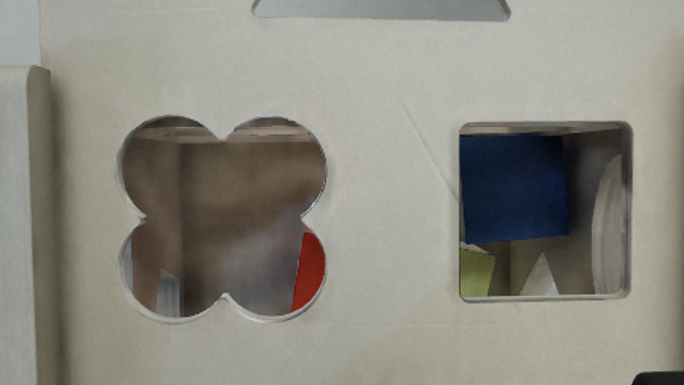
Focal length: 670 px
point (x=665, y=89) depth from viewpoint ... 0.127 m.
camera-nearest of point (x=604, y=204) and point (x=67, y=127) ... Point (x=67, y=127).
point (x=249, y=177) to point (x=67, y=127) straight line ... 0.120 m.
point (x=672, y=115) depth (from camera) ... 0.127 m.
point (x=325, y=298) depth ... 0.126 m.
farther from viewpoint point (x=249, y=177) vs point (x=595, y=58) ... Point (x=249, y=177).
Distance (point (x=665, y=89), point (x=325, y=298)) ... 0.076 m.
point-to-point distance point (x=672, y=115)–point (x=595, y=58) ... 0.019 m.
